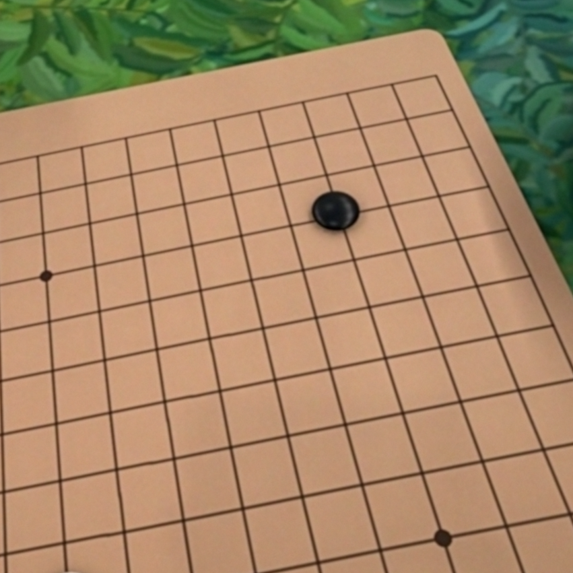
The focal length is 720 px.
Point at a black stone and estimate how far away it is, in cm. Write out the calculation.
Pixel: (347, 211)
Endpoints: (311, 210), (360, 210)
Size in pixels = 360 - 311 = 49 px
Physical size: about 2.2 cm
Depth = focal length * physical size / size in pixels = 720 * 2.2 / 49 = 32.3 cm
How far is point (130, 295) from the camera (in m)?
0.319
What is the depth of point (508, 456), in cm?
26.8
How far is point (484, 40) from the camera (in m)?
0.375
